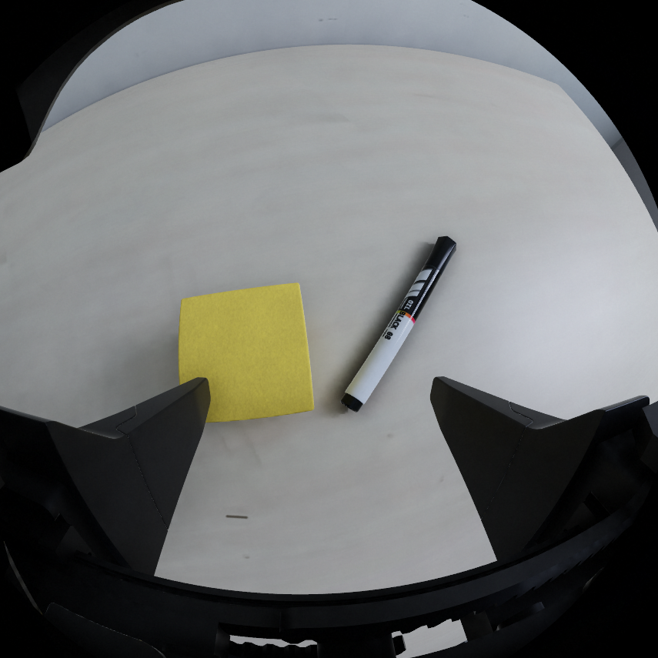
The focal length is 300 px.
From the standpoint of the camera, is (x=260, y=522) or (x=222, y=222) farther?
(x=222, y=222)

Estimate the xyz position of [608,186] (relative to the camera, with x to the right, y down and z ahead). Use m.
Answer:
(0.452, -0.222, 0.298)

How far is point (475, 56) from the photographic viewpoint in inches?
12.78

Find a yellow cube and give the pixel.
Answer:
(252, 322)

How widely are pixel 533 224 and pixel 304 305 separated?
245mm

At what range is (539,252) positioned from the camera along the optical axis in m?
0.237

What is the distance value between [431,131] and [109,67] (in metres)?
0.393

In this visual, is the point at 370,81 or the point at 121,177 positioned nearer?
the point at 121,177

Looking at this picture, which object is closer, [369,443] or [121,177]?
[369,443]

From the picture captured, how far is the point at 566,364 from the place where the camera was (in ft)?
0.708

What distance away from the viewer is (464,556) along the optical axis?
0.566 feet

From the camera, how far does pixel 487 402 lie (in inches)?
3.26

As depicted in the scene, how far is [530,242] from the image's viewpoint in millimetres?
238

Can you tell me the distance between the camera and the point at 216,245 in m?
0.203

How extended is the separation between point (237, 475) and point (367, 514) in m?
0.090

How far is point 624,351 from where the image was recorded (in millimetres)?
231

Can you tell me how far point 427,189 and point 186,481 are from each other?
293 millimetres

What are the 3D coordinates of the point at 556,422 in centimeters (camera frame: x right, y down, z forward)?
(6.2, 2.5, 6.3)
